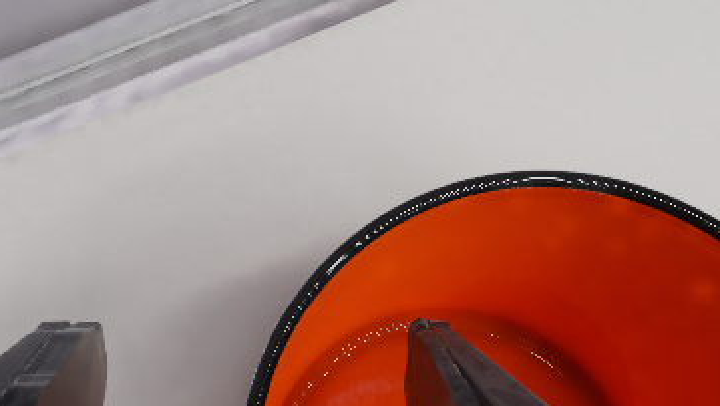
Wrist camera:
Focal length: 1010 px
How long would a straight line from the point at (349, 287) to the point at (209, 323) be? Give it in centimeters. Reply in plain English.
As the crow flies, the point at (349, 287) to the point at (209, 323) is 6.0 cm.
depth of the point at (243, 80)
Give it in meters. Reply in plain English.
Looking through the camera, the point at (243, 80) is about 0.246 m away.
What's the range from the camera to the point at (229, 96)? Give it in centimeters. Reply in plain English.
Looking through the camera, the point at (229, 96) is about 24.4 cm away.
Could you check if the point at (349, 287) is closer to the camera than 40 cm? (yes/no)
Yes.
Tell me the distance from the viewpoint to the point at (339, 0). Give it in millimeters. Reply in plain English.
From the viewpoint of this photo, the point at (339, 0) is 268 mm away.
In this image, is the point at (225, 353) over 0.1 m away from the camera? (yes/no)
Yes.
